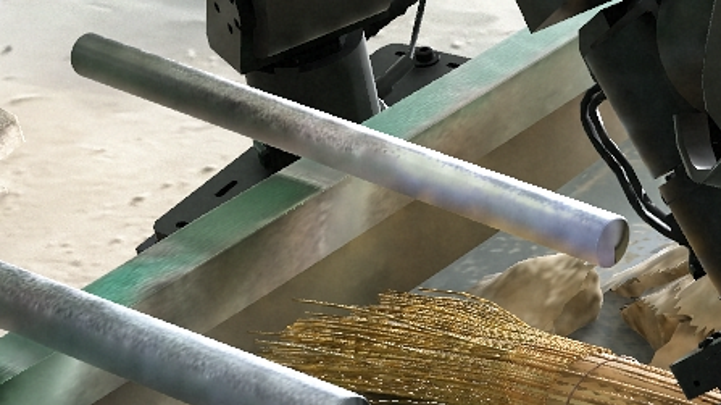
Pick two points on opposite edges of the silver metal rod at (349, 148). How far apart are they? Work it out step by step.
True size ≈ 2.0 cm
Endpoints: (341, 170), (358, 124)
Size in the image = √((358 - 341)² + (170 - 124)²) = 49 px
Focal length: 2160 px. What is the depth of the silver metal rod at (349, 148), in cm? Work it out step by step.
Depth = focal length · true size / size in the image = 2160 · 2.0 / 49 = 88.2 cm
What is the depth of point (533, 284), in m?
0.896
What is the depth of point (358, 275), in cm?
89.4
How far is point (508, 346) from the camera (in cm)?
80.8
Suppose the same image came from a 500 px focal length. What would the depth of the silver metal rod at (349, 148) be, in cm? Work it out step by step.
Depth = focal length · true size / size in the image = 500 · 2.0 / 49 = 20.4 cm
